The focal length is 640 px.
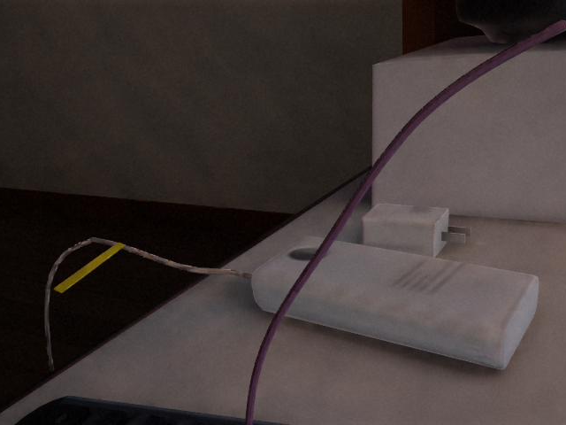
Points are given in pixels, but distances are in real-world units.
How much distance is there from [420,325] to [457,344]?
0.063 ft

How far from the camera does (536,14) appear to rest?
1.611ft

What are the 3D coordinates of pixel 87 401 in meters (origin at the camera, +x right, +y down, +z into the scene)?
(-0.087, 0.085, 0.286)

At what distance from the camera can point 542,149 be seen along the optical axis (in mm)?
473

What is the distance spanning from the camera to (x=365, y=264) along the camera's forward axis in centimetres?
36.8

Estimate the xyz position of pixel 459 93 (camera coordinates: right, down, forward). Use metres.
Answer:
(0.134, -0.090, 0.490)

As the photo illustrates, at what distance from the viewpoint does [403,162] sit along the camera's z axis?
1.732ft

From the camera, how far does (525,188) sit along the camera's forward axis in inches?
19.18

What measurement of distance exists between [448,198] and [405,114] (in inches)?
2.99

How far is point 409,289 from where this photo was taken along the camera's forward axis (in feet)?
1.097

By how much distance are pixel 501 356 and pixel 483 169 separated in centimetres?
23.1

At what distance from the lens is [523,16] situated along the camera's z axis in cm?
50.3

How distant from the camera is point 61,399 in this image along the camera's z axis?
0.290m

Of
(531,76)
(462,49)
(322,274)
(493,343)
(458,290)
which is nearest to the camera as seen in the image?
(493,343)

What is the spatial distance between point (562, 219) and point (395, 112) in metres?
0.149

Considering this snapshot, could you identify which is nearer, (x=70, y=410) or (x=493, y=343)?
(x=70, y=410)

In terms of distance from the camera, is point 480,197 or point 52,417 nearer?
point 52,417

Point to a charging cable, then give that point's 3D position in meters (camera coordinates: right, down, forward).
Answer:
(108,255), at (-0.121, 0.030, 0.441)
